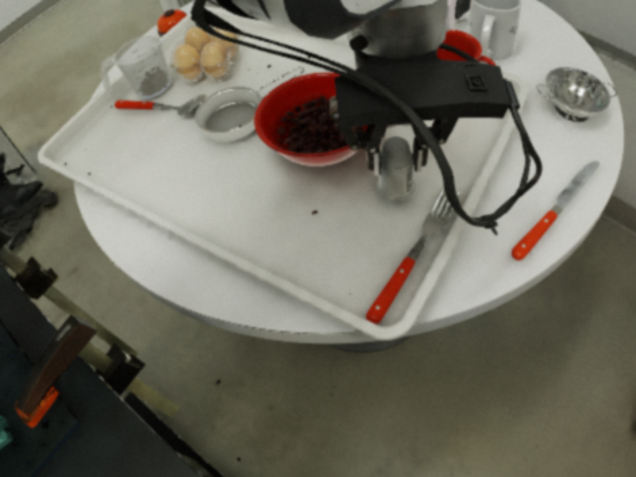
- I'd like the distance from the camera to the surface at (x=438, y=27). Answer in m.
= 0.364
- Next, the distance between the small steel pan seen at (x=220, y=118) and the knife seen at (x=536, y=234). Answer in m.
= 0.470
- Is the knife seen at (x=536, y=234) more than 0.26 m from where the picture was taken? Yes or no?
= yes
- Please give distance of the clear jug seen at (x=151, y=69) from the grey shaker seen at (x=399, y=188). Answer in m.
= 0.450
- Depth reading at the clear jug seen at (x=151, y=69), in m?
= 0.725
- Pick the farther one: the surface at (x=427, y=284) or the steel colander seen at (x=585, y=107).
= steel colander seen at (x=585, y=107)
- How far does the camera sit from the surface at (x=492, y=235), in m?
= 0.542
